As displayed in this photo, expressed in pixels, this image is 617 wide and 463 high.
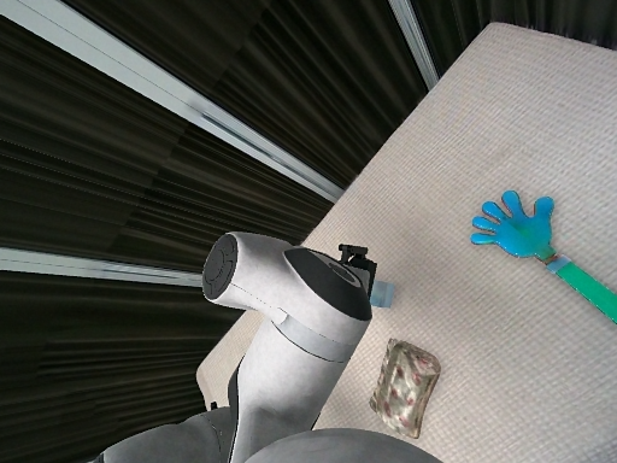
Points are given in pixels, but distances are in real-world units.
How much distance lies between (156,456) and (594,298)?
60.7 cm

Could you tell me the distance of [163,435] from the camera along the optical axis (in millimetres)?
348

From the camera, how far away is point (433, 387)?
1.744ft

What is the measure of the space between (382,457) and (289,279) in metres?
0.20

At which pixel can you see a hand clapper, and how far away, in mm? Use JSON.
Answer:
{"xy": [528, 241], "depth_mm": 487}

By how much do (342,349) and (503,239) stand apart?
1.297 feet

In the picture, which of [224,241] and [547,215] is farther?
[547,215]

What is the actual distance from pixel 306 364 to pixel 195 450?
21.8 cm

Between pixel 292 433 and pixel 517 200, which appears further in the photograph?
pixel 517 200

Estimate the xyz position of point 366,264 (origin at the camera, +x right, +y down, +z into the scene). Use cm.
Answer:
(7.7, 4.4, 39.5)

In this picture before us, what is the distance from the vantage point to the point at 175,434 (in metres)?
0.36

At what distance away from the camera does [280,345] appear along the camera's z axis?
269mm

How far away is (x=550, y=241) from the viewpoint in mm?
475

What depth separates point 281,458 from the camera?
91 mm

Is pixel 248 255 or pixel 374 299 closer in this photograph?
pixel 248 255

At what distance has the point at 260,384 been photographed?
271 millimetres

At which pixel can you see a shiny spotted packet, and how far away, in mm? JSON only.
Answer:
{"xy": [397, 393], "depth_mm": 536}

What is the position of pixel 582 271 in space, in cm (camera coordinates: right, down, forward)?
(40.8, 6.0, 44.5)

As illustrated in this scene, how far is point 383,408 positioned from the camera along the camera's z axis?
0.55 metres
